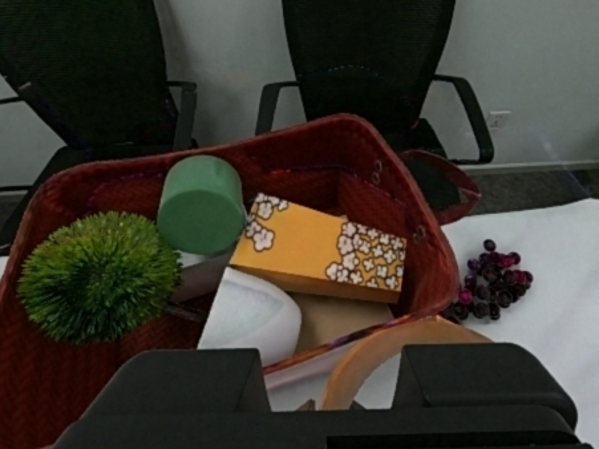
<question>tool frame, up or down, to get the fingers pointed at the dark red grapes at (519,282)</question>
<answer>down</answer>
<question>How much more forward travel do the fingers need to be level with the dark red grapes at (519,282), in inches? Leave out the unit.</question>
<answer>9.3</answer>
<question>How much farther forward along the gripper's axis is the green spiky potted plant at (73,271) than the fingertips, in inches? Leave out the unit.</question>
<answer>4.7</answer>
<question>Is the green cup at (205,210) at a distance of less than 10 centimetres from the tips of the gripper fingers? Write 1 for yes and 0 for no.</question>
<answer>0</answer>
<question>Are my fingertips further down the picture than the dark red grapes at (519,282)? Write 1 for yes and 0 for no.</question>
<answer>1</answer>
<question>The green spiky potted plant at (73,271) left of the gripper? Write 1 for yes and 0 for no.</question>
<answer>1</answer>
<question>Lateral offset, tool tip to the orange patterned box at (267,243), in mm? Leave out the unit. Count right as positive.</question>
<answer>-60</answer>
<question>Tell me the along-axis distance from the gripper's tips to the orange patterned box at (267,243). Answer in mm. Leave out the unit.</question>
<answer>180</answer>
